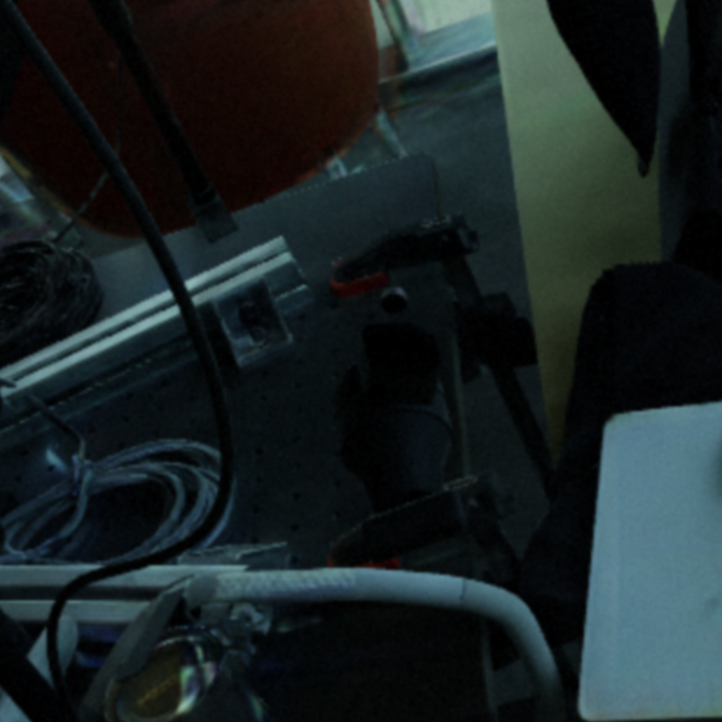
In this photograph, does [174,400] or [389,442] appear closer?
[389,442]

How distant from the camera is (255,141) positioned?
2.07 m

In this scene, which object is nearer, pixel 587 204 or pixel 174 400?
pixel 174 400

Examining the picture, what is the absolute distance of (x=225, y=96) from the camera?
78.58 inches

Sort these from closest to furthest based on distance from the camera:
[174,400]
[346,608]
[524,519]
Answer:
[346,608], [174,400], [524,519]

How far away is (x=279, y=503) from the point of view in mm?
839

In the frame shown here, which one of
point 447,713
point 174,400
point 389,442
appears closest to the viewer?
point 389,442

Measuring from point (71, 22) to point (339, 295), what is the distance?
3.549ft

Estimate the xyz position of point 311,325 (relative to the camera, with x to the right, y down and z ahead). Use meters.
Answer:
(-0.034, -0.025, 0.965)

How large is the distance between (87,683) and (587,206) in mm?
500

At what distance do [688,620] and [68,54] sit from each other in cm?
147.1

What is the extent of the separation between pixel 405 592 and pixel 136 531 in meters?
0.23

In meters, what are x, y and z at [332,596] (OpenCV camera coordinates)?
(-0.013, 0.118, 0.715)

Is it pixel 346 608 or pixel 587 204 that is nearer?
pixel 346 608

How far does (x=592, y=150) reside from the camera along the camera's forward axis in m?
1.10

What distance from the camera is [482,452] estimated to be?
1941 millimetres

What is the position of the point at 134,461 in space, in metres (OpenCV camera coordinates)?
(-0.143, 0.063, 0.902)

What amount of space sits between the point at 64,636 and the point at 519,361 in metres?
0.39

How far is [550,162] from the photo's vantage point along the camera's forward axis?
110.8cm

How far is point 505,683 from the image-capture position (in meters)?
1.64

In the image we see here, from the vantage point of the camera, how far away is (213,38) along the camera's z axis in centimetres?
192.5

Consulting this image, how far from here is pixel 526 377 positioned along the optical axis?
202.1 centimetres

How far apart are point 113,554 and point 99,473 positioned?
0.213ft
